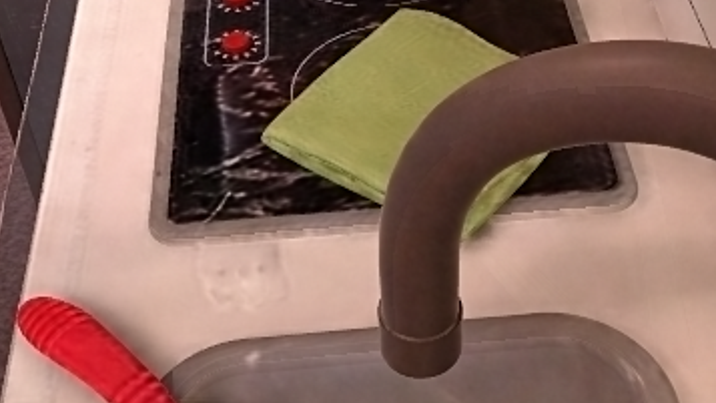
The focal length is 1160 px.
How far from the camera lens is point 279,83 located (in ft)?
1.702

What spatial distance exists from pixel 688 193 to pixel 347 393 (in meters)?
0.161

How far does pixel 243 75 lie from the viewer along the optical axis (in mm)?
524

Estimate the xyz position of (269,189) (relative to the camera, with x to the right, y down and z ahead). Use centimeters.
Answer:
(-3.6, -0.5, 47.1)

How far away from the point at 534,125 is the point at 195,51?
325 mm

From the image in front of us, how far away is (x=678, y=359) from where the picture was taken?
0.405 metres

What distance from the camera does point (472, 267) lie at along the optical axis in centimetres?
44.1

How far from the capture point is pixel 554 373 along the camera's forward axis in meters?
0.418

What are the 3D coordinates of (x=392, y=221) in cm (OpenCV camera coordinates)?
(0.8, 0.5, 28.0)

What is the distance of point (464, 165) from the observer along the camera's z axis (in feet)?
0.834

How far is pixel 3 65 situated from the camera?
89.5 cm

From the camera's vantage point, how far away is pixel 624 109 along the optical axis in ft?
0.738

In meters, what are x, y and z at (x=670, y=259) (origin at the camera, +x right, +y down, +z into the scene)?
(0.119, 0.022, 0.438)

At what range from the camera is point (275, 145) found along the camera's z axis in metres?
0.485
